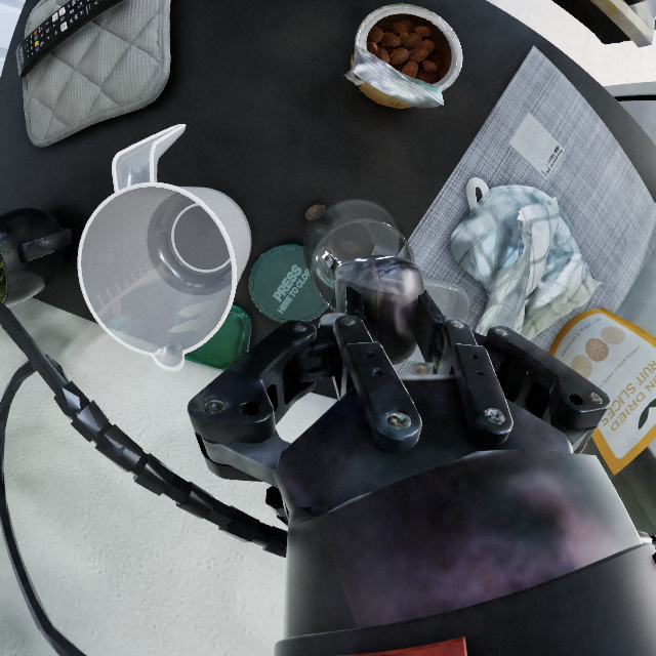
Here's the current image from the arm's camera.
Operator: is the translucent jug located at <164, 272> nearer to camera compared to the opened yellow can located at <378, 86>
Yes or no?
Robot: No.
Operator: The opened yellow can located at <378, 86> and the checked towel located at <542, 254>: distance? A rough figure will do.
Robot: 23 cm.
Operator: How far does the checked towel located at <542, 254> lie from the point of view of this shot? A rough figure will do.
Robot: 29 cm.
Operator: Which is farther away in this picture, the surface at <265, 454> or the surface at <567, 269>?
Robot: The surface at <567, 269>.
Operator: how far away is the surface at <81, 119> from the camera in this shot
A rough figure will do.
Robot: 23 cm.
